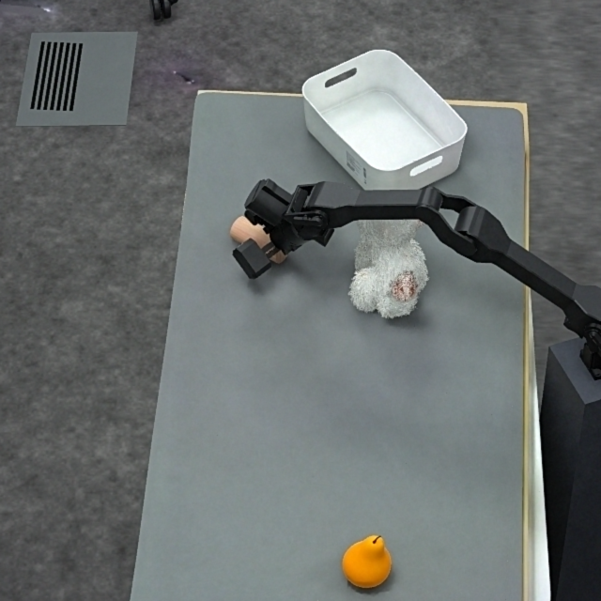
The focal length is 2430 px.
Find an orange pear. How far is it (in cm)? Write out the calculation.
Pixel: (362, 572)
Endpoints: (345, 575), (388, 553)
Size in the image = √((388 - 345)² + (575 - 553)²) = 48 px
Actual size ≈ 7.5 cm
Depth = focal length · actual size / size in the image = 2430 · 7.5 / 48 = 379.7 cm
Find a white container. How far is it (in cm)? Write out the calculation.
Pixel: (396, 116)
Endpoints: (331, 68), (438, 180)
Size in the image = √((438 - 331)² + (180 - 68)²) = 155 px
Actual size ≈ 29.9 cm
Depth = focal length · actual size / size in the image = 2430 · 29.9 / 155 = 468.8 cm
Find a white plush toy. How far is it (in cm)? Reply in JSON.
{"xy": [385, 275], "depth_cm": 413.5}
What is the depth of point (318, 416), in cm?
403.5
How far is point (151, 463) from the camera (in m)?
3.963
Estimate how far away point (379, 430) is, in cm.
401.6
